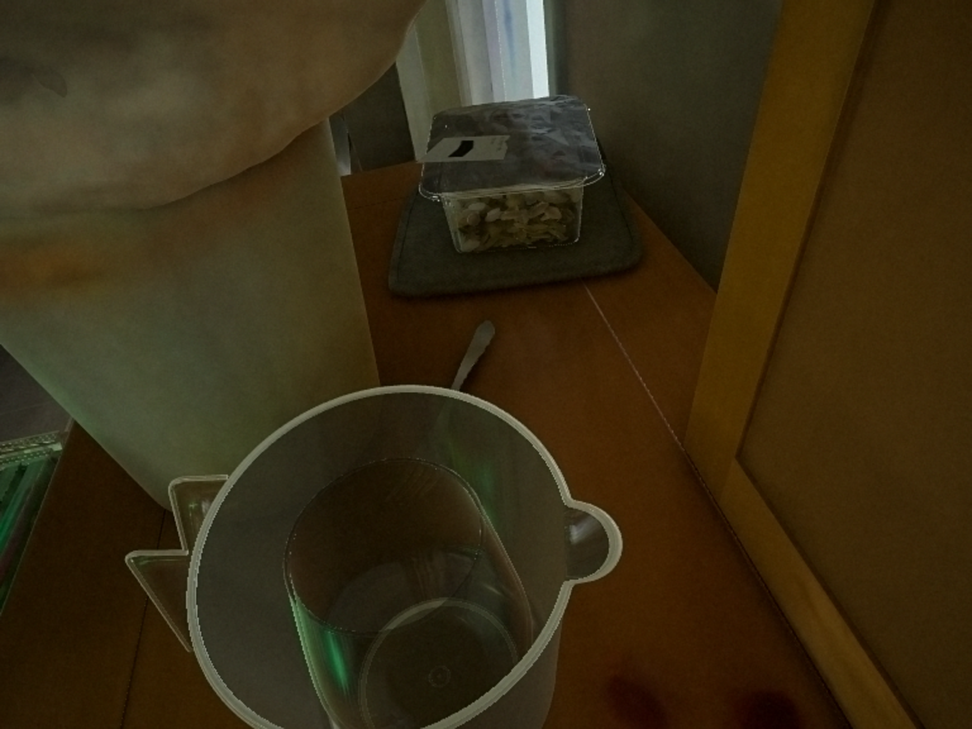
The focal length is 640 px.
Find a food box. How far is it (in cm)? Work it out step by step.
Location: (530, 128)
Opposite edges: (426, 153), (593, 134)
Span in pixels = √((593 − 426)² + (153 − 134)²) = 168 px
Real span ≈ 13.9 cm
Depth = focal length × real span / span in pixels = 640 × 13.9 / 168 = 53.0 cm
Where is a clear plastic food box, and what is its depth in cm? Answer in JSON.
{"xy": [475, 228], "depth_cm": 52.1}
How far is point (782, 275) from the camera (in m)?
0.251
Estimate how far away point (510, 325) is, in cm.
48.0
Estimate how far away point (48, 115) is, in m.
0.202
